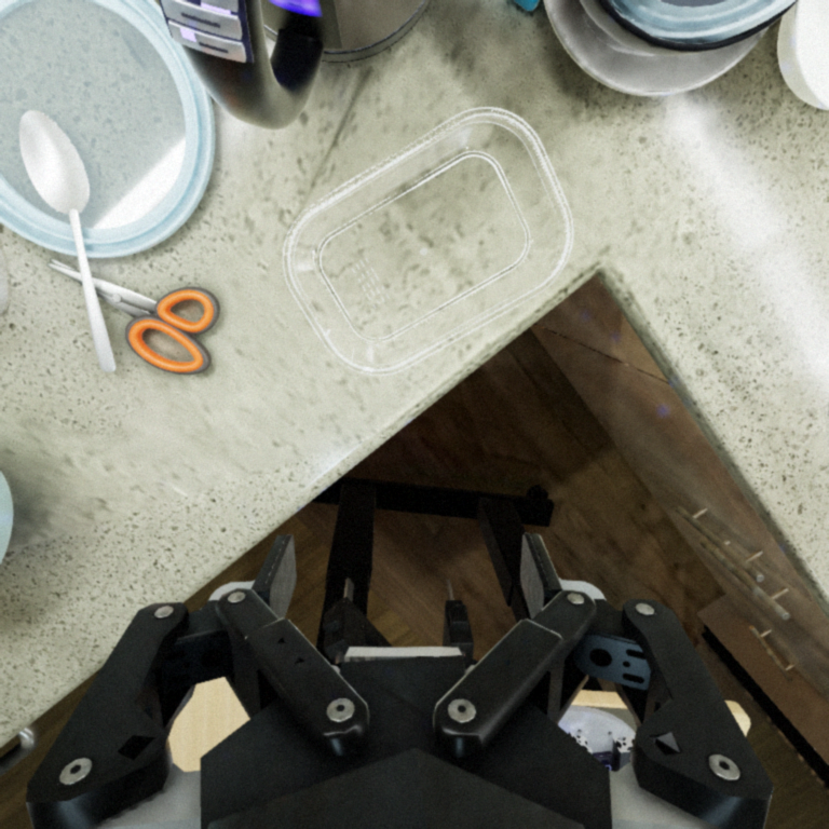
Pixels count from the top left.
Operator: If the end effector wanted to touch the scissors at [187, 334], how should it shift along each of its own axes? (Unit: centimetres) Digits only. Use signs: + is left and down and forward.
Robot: [+17.9, -5.9, +21.9]
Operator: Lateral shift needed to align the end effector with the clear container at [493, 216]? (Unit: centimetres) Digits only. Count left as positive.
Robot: -6.5
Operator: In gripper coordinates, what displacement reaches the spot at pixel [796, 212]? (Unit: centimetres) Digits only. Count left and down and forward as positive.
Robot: [-31.2, -15.3, +25.3]
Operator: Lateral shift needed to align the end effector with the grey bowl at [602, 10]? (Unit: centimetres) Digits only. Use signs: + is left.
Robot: -11.3
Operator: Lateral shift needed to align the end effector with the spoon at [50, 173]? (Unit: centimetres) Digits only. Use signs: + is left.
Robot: +26.2
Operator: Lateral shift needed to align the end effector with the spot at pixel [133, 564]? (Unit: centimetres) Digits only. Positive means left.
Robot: +26.0
